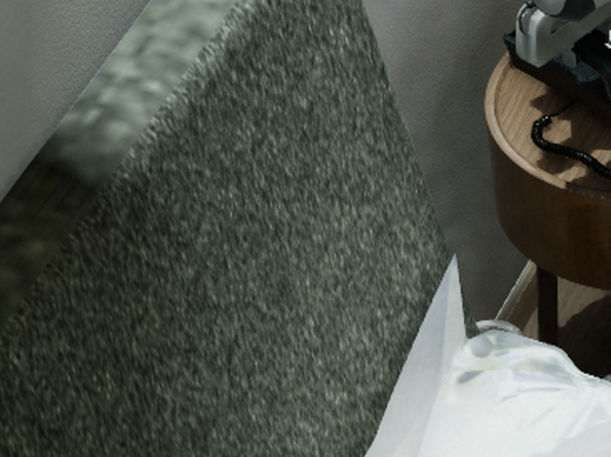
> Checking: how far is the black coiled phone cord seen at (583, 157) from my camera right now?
about 4.48 m
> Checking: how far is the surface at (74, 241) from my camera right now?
about 3.56 m
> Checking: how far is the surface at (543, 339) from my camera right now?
about 4.72 m
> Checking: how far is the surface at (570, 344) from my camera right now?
about 5.05 m
